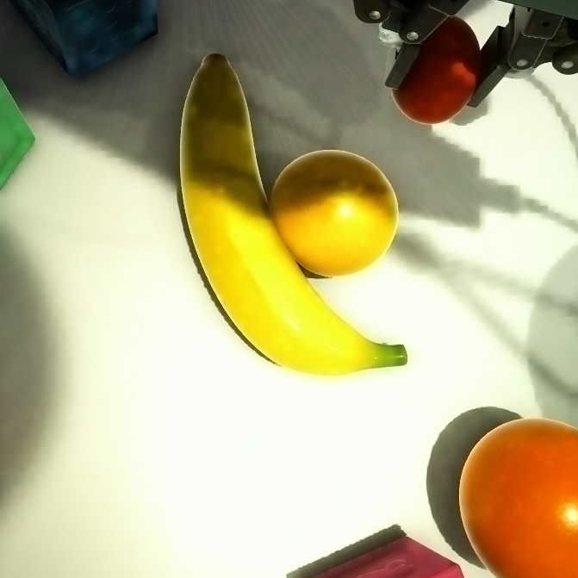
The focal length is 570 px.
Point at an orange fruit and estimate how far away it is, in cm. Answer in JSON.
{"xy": [576, 509], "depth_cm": 21.7}
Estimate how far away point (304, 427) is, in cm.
27.3
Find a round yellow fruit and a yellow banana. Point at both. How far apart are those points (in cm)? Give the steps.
Round yellow fruit: pixel (313, 214), depth ≈ 24.8 cm
Yellow banana: pixel (289, 330), depth ≈ 25.1 cm
Offset across the image ≈ 5.2 cm
Depth offset = 25.1 − 24.8 = 0.3 cm
Straight-line distance = √(offset across the image² + depth offset²) = √(5.2² + 0.3²) = 5.2 cm
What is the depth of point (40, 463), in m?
0.25
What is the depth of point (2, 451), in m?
0.24
